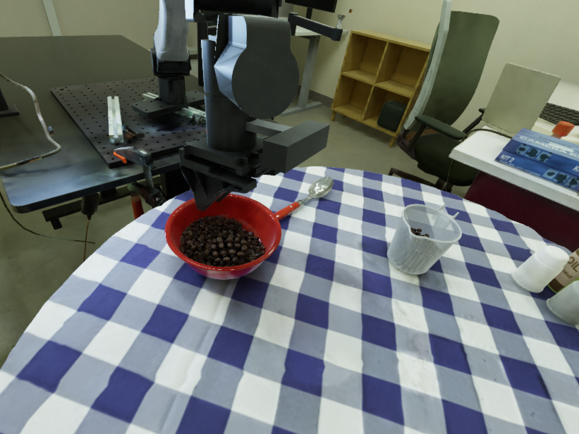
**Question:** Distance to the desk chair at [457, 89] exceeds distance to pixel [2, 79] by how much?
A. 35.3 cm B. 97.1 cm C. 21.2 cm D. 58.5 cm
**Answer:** B.

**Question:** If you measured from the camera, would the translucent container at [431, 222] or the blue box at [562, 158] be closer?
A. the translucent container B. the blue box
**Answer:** A.

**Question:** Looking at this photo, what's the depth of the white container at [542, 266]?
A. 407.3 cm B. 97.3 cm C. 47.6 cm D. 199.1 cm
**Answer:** C.

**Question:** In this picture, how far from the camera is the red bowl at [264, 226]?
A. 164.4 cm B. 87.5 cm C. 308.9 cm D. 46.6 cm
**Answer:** D.

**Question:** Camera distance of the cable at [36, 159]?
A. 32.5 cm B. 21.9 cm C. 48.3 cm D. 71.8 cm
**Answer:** C.

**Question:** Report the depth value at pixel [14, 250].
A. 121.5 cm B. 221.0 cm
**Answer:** A.

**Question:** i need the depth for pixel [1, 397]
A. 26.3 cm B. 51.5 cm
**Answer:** A.

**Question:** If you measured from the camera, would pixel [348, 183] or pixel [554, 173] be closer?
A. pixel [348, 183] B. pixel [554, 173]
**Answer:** A.

